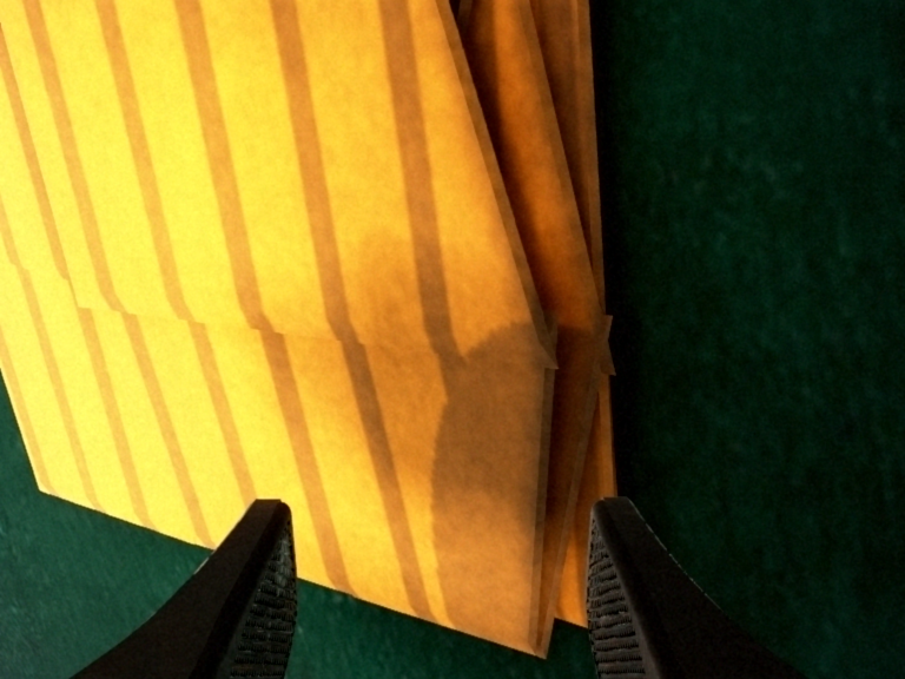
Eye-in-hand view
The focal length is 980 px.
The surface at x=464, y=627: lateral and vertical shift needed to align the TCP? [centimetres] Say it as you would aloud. zero centimetres to the right, six centimetres down
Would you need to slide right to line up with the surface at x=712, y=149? yep
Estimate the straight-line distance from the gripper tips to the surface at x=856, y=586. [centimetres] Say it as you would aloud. nine centimetres
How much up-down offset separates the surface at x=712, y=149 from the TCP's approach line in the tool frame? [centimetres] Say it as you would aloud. six centimetres up
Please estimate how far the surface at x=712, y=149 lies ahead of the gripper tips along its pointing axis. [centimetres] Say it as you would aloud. four centimetres
